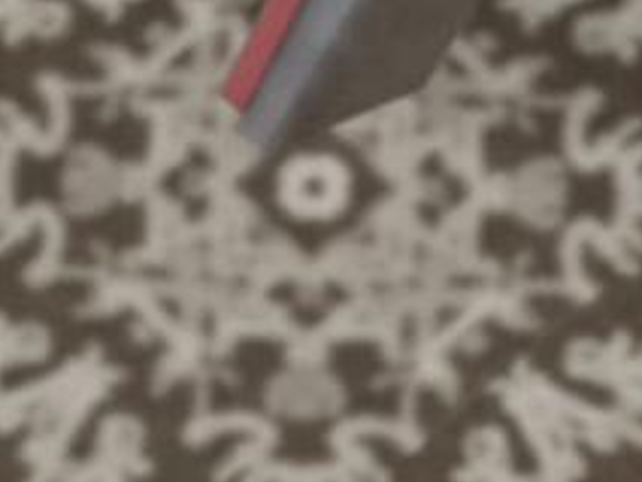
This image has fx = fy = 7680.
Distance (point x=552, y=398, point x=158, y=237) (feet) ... 0.3
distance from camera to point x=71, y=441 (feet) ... 4.9
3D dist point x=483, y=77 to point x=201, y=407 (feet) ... 0.3
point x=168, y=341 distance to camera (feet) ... 4.9
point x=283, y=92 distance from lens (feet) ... 2.1
